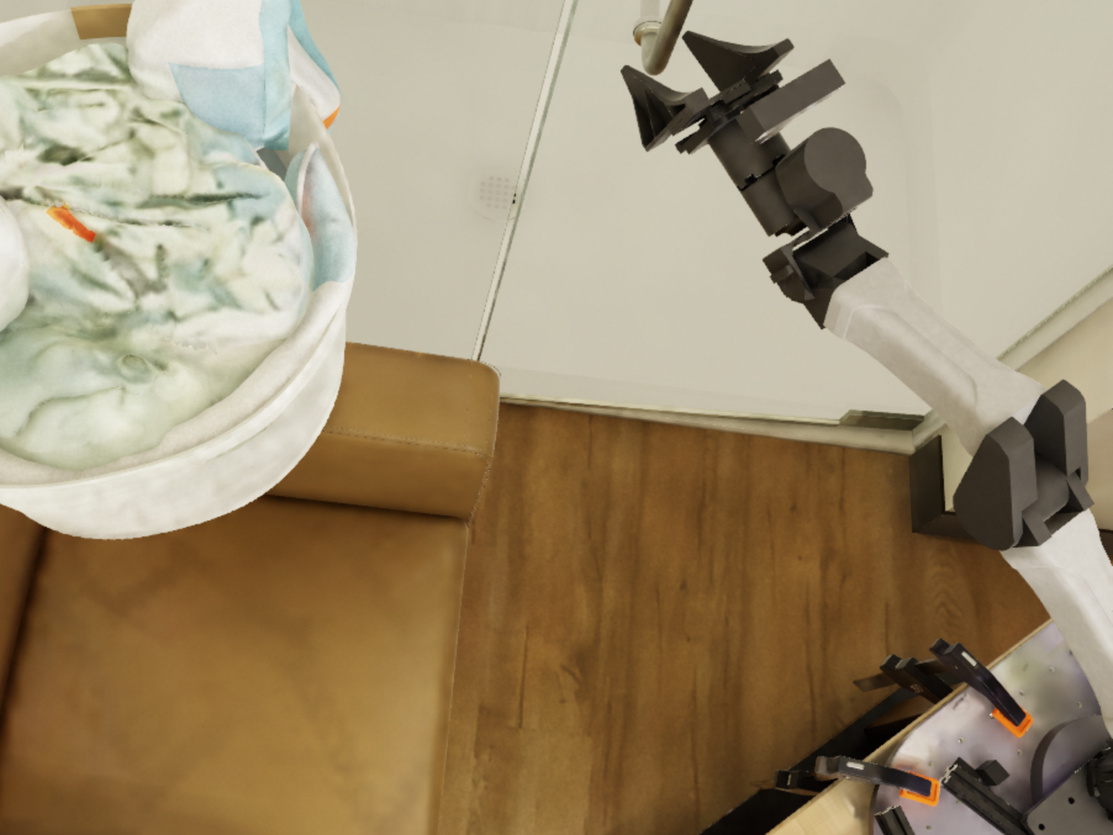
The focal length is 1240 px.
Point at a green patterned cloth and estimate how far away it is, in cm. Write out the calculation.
Position in the image: (172, 232)
Opposite edges: (74, 50), (171, 429)
Span in the image = √((171 - 74)² + (429 - 50)²) = 391 px
Real span ≈ 31.7 cm
Depth = focal length × real span / span in the image = 1240 × 31.7 / 391 = 100.5 cm
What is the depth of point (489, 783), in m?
1.870
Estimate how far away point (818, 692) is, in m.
1.978
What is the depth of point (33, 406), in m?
0.947
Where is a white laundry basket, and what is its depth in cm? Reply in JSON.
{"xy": [127, 512], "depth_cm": 107.4}
